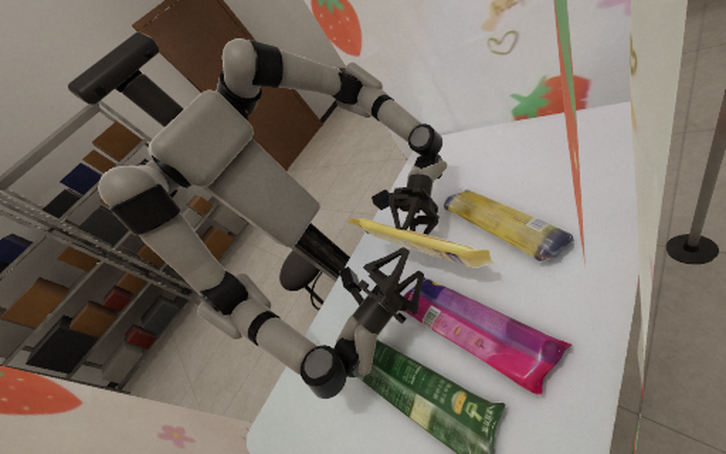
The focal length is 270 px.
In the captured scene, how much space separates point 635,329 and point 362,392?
990 mm

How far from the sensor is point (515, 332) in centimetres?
43.9

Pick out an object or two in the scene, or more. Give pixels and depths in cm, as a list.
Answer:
- green pasta bag [474, 424]: 40.1 cm
- yellow pasta bag [394, 234]: 55.2 cm

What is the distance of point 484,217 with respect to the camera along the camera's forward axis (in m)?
0.602

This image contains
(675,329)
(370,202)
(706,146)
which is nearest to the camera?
(675,329)

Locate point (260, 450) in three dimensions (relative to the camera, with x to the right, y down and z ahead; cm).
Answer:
(-22.8, 49.6, 61.0)

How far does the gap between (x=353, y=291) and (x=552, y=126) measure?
24.79 inches

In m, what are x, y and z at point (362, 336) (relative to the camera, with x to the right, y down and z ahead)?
(-0.001, 0.181, 0.452)

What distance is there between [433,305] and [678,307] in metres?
0.962

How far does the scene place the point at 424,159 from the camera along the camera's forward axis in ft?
2.084

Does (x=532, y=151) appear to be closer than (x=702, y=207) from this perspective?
Yes

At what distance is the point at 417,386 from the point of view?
476 mm

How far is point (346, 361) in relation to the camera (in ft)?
1.510

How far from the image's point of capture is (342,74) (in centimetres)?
69.7

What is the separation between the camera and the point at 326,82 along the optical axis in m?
0.693

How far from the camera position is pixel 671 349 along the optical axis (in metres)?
0.852

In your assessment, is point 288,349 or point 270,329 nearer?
point 288,349

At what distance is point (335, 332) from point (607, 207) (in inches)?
24.46
